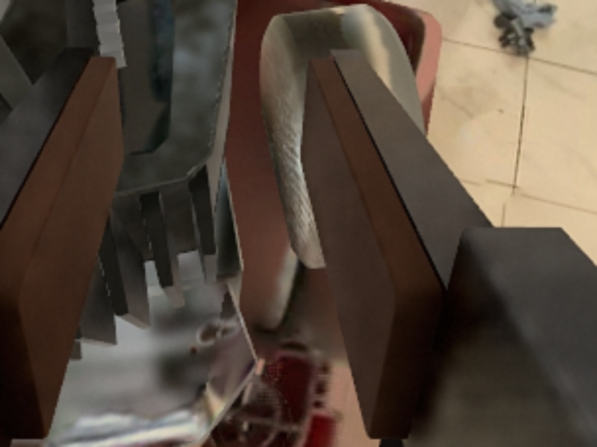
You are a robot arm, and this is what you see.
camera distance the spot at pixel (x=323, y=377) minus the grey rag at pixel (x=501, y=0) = -1040 mm
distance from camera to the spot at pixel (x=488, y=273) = 35 mm
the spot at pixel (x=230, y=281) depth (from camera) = 193 mm
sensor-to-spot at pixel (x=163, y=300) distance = 188 mm
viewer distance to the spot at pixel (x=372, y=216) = 49 mm
